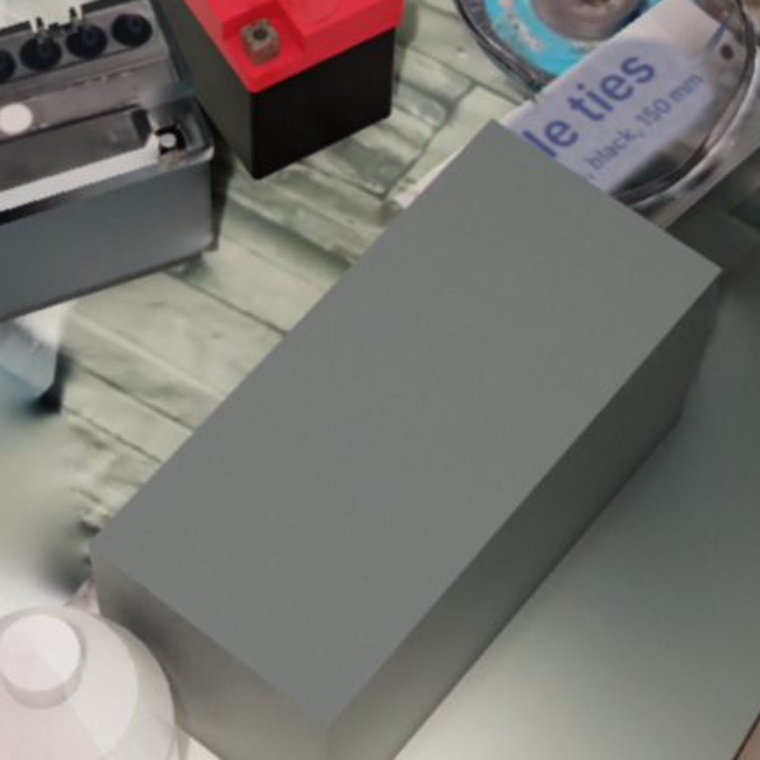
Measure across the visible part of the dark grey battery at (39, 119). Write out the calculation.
Actual size ≈ 10.9 cm
Edge pixels: (10, 26), (93, 292)
Apparent size = √((93 − 10)² + (292 − 26)²) = 279 px
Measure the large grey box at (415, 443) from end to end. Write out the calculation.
Actual size ≈ 23.8 cm
Edge pixels: (177, 726), (619, 202)
Apparent size = √((619 − 177)² + (726 − 202)²) = 686 px
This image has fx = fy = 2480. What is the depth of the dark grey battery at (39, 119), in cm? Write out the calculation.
Distance from the camera = focal length × actual size / apparent size = 2480 × 10.9 / 279 = 96.9 cm
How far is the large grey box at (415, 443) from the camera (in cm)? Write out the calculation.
Distance from the camera = focal length × actual size / apparent size = 2480 × 23.8 / 686 = 86.0 cm
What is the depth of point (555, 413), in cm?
82.7
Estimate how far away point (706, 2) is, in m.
1.041
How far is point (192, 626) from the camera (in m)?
0.791
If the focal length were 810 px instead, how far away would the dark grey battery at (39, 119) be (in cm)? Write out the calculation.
Distance from the camera = focal length × actual size / apparent size = 810 × 10.9 / 279 = 31.6 cm
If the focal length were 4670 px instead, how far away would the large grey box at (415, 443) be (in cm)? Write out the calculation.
Distance from the camera = focal length × actual size / apparent size = 4670 × 23.8 / 686 = 162.0 cm
